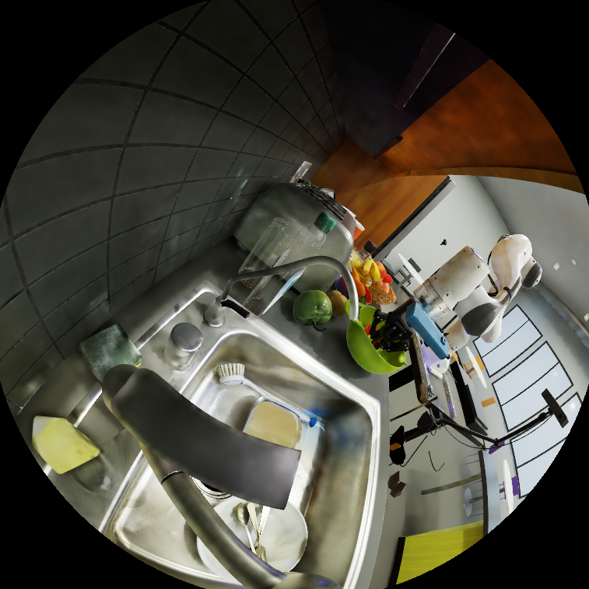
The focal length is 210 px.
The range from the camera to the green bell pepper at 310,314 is 43.6 cm.
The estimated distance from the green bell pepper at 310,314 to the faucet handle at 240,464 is 37.0 cm.
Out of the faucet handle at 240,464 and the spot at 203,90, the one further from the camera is the spot at 203,90.
